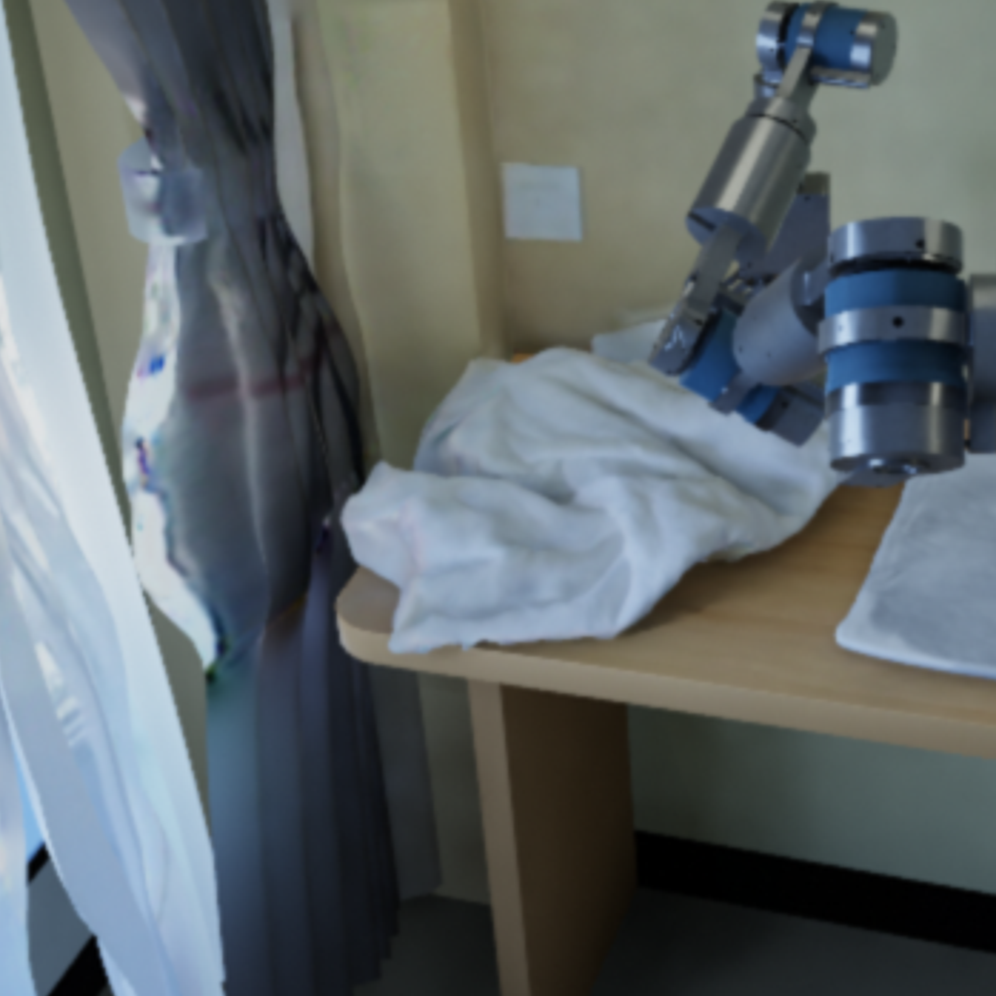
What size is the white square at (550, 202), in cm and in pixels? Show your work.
Actual size ≈ 8.5 cm
Edges: (502, 202), (578, 202)
Size in the image = 578 - 502 = 76 px
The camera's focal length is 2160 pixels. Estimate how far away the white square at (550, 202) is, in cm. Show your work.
Depth = focal length · actual size / size in the image = 2160 · 8.5 / 76 = 241.6 cm
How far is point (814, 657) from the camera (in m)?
1.91
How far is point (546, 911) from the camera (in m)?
2.44
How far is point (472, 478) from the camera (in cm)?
209.3
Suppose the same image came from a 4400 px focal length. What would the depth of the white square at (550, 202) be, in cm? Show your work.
Depth = focal length · actual size / size in the image = 4400 · 8.5 / 76 = 492.1 cm
